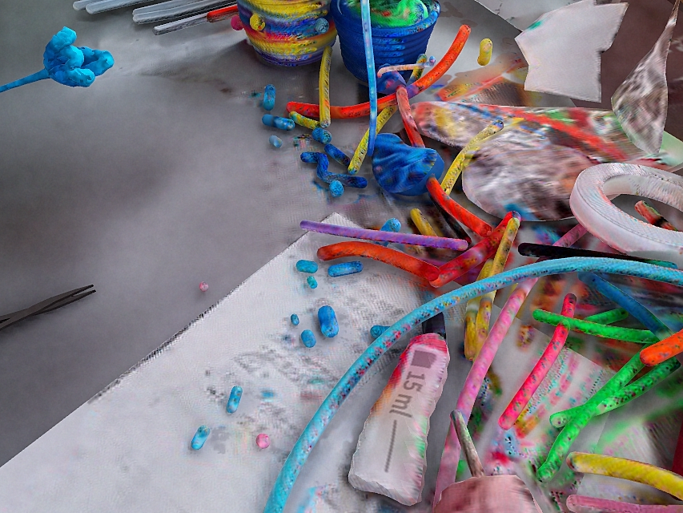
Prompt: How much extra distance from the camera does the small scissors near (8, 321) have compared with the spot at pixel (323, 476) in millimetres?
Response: 50

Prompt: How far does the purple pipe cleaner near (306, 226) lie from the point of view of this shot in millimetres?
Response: 286

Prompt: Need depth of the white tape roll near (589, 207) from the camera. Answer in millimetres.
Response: 261

